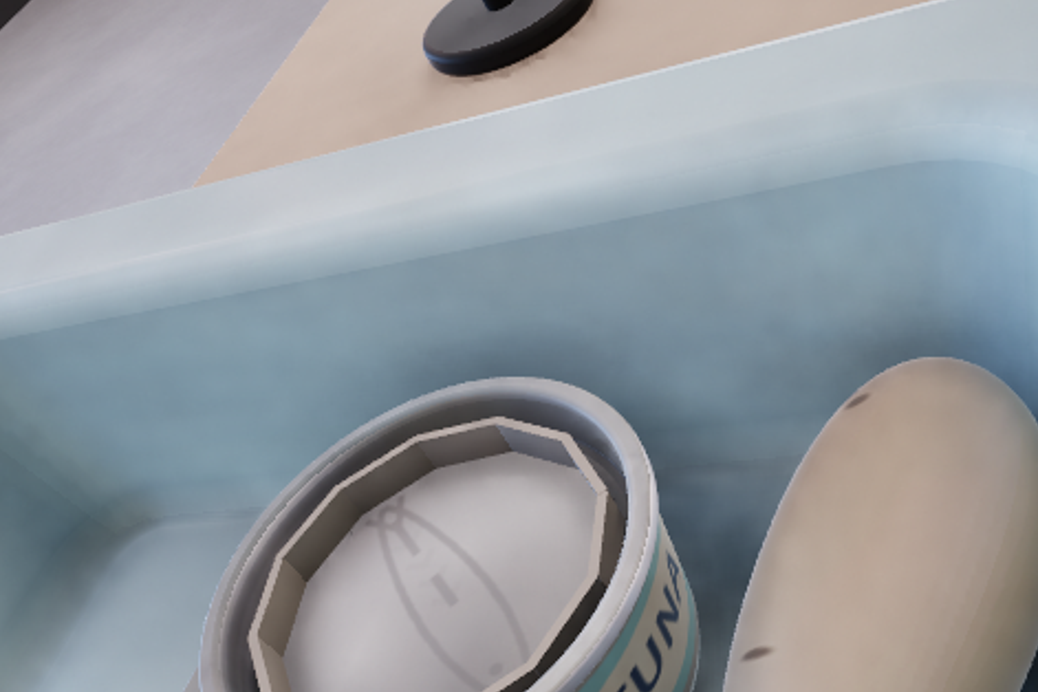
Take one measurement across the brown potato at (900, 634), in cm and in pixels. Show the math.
Real size ≈ 3.2 cm
Edges: (751, 574), (1022, 683)
Apparent size = √((1022 − 751)² + (683 − 574)²) = 292 px
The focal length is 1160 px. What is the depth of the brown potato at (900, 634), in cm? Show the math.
Distance = focal length × real size ÷ apparent size = 1160 × 3.2 ÷ 292 = 12.7 cm
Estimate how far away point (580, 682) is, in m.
0.131
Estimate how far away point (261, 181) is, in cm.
19.7
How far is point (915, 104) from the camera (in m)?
0.141
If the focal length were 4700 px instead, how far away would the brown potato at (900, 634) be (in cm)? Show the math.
Distance = focal length × real size ÷ apparent size = 4700 × 3.2 ÷ 292 = 51.5 cm
